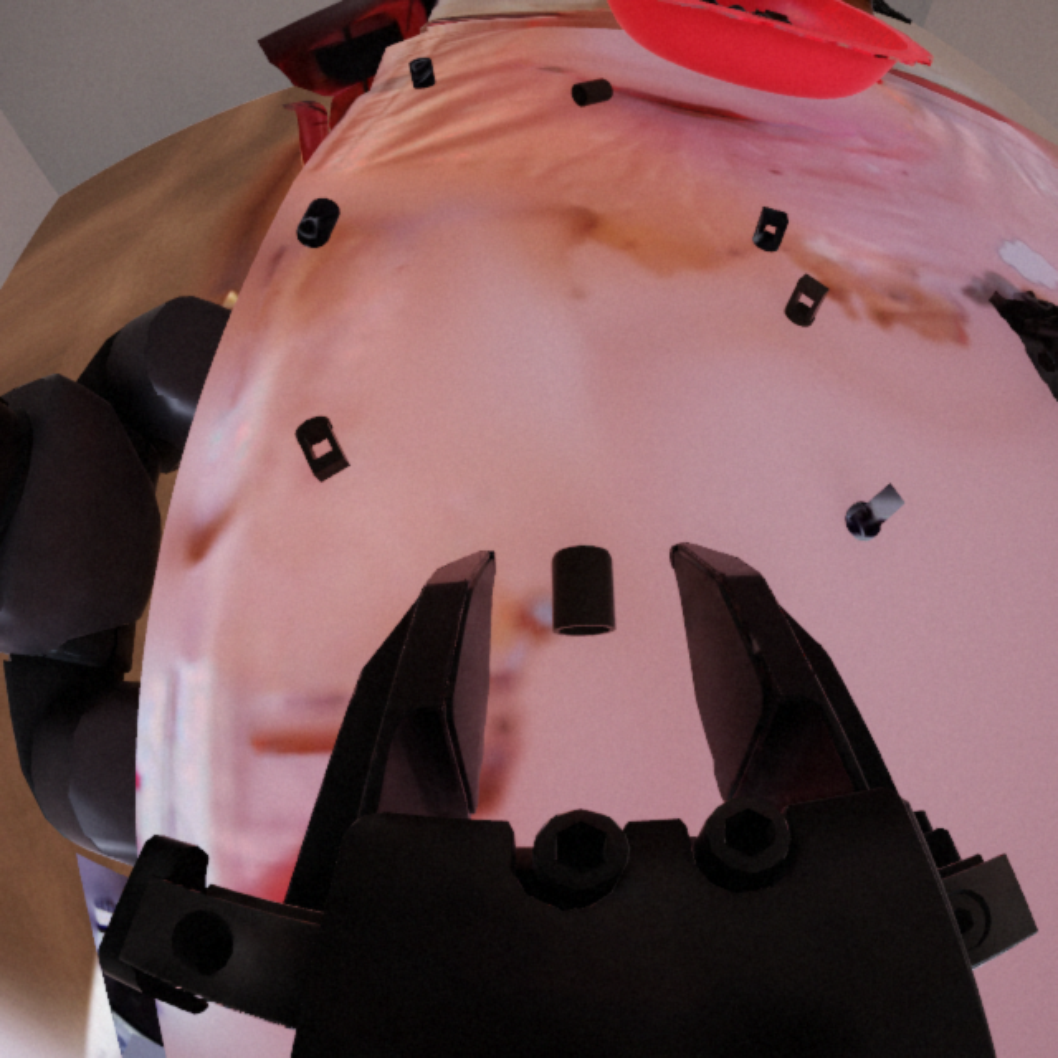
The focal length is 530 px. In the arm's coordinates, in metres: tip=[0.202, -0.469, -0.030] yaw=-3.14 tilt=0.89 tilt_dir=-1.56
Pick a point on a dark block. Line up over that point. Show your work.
Dark block: at (339, 462)
Where the gripper would land: (581, 571)
Offset right in the image: about -0.066 m
Offset up in the image: about 0.035 m
Image right, in the arm's axes = (cos(yaw), sin(yaw)) = (cos(-3.14), sin(-3.14)) = (-1.000, -0.002)
Image up, in the arm's axes = (-sin(yaw), cos(yaw)) = (0.002, -1.000)
Move = offset right * image right + offset up * image up = -0.066 * (-1.000, -0.002) + 0.035 * (0.002, -1.000) = (0.066, -0.035) m
New position = tip + move = (0.202, -0.469) + (0.066, -0.035) = (0.268, -0.504) m
Distance to move = sqrt(0.066^2 + (-0.035)^2) = 0.075 m
Lined up before the move (within 0.02 m)? 0.075 >= 0.02, so no
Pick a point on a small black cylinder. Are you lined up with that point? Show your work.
Small black cylinder: at (326, 215)
Where the gripper would land: (581, 571)
Offset right in the image: about -0.096 m
Offset up in the image: about 0.150 m
Image right, in the arm's axes = (cos(yaw), sin(yaw)) = (cos(-3.14), sin(-3.14)) = (-1.000, -0.002)
Image up, in the arm's axes = (-sin(yaw), cos(yaw)) = (0.002, -1.000)
Move = offset right * image right + offset up * image up = -0.096 * (-1.000, -0.002) + 0.150 * (0.002, -1.000) = (0.096, -0.150) m
New position = tip + move = (0.202, -0.469) + (0.096, -0.150) = (0.298, -0.619) m
Distance to move = sqrt(0.096^2 + (-0.150)^2) = 0.178 m
Lined up (within 0.02 m)? 0.178 >= 0.02, so no
